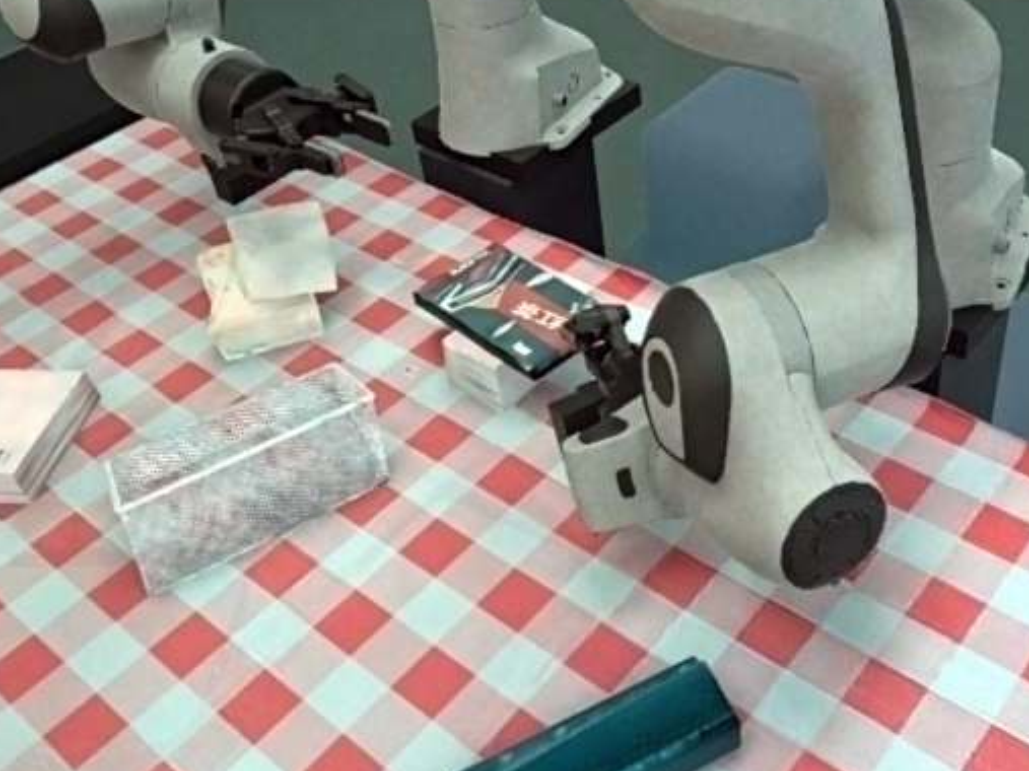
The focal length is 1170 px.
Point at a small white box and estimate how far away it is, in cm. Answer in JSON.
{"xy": [504, 388], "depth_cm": 95.5}
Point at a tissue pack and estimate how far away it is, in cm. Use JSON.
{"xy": [268, 268], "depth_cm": 106.9}
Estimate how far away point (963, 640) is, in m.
0.758
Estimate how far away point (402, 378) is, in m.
1.011
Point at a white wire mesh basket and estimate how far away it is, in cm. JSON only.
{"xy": [187, 481], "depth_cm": 81.2}
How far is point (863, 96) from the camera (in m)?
0.599
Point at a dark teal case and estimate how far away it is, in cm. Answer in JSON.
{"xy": [593, 759], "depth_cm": 67.8}
